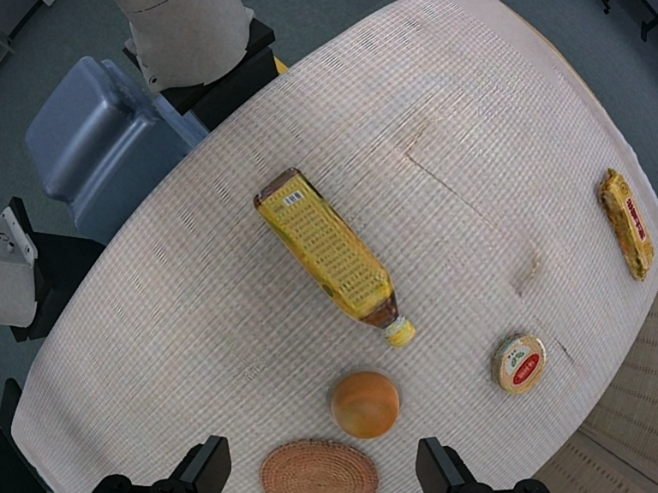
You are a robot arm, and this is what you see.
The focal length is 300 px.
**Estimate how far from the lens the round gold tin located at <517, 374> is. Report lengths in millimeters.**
293 mm

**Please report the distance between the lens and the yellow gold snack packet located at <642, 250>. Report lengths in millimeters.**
286 mm

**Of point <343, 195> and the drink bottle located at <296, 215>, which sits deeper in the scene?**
Point <343, 195>

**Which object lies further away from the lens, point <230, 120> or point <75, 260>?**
Point <75, 260>

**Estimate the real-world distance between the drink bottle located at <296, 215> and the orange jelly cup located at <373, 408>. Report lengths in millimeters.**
207 mm

